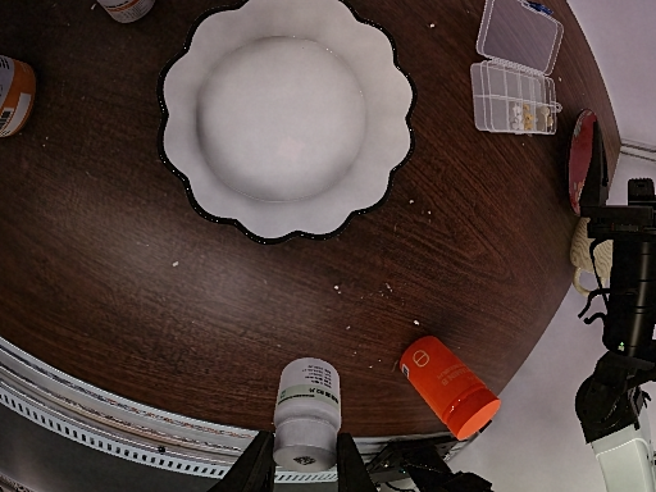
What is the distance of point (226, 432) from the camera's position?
0.25 metres

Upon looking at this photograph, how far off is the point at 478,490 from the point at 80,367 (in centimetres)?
50.6

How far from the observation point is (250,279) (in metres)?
0.20

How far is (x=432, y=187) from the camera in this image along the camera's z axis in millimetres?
223

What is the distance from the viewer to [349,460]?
0.252 ft

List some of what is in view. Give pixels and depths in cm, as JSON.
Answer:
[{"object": "clear plastic pill organizer", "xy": [537, 40], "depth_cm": 18.1}, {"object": "white scalloped bowl", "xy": [240, 122], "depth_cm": 15.5}, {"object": "small white pill bottle", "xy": [297, 386], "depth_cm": 11.2}, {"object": "orange bottle", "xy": [443, 378], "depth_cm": 22.7}]

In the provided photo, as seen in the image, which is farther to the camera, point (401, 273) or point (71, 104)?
point (401, 273)

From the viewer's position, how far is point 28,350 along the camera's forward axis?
147mm

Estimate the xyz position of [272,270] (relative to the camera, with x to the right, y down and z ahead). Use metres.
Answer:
(-0.040, 0.018, 0.202)

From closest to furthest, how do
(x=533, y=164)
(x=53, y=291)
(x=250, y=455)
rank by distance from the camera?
(x=250, y=455) → (x=53, y=291) → (x=533, y=164)

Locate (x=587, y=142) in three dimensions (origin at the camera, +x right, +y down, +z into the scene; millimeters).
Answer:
(387, -154, 284)

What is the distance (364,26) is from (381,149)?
7.7 centimetres

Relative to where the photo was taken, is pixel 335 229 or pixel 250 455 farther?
pixel 335 229

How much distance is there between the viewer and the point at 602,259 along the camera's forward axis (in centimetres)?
29.6

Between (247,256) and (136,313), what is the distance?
9.9 centimetres

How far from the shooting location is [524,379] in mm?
466

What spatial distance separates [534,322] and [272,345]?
1.422 ft

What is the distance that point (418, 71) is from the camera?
18.4 cm
